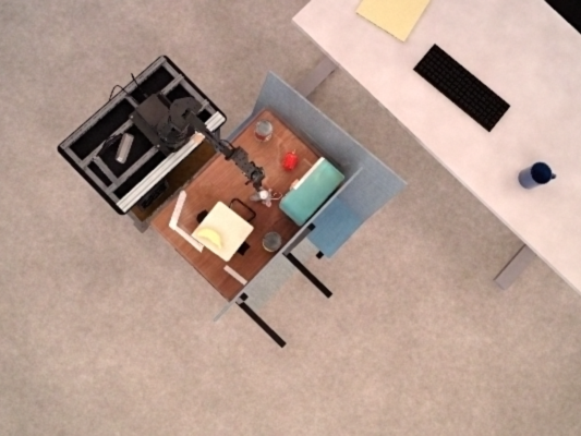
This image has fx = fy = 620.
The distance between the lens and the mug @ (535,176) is 2.25 m.
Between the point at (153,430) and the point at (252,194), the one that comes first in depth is the point at (252,194).
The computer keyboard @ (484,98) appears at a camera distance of 2.26 m.
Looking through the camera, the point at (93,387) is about 2.67 m away.
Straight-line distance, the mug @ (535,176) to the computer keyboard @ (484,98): 0.33 m.
